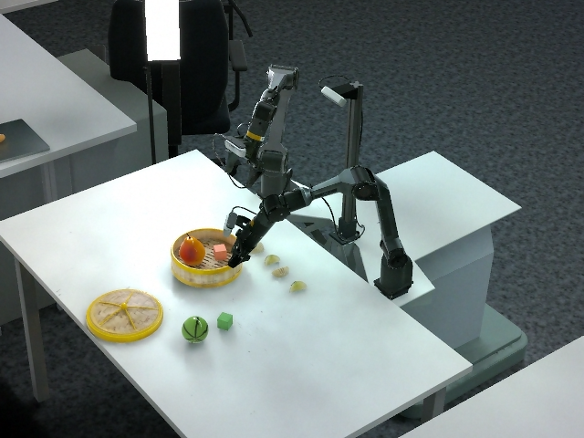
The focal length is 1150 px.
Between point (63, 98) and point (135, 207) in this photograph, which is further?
point (63, 98)

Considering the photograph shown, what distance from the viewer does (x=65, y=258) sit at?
139.55 inches

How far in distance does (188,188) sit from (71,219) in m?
0.41

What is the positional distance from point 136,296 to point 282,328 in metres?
0.44

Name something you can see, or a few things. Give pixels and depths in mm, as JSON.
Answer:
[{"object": "orange pear", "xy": [196, 250], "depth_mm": 3452}, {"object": "dark grey slab", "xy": [15, 140], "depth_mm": 4106}, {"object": "bamboo steamer lid", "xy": [116, 318], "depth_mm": 3278}, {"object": "green toy watermelon", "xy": [192, 329], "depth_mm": 3196}]

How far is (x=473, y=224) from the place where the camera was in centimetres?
379.4

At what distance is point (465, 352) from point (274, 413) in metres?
1.33

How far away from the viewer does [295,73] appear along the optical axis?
3706mm

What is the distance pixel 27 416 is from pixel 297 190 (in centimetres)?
146.9

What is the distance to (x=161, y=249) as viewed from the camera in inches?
141.58

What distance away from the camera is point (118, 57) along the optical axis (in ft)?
14.81

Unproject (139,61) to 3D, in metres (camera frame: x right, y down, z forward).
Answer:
(-0.600, -0.617, 4.503)

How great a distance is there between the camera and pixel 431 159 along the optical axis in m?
4.11

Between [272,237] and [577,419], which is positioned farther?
[272,237]

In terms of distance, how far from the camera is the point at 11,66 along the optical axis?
457.9 cm

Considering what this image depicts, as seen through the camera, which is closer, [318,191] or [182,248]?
[318,191]

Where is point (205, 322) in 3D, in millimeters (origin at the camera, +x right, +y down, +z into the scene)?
(-242, 291, 3224)

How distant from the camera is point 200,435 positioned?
2957 mm
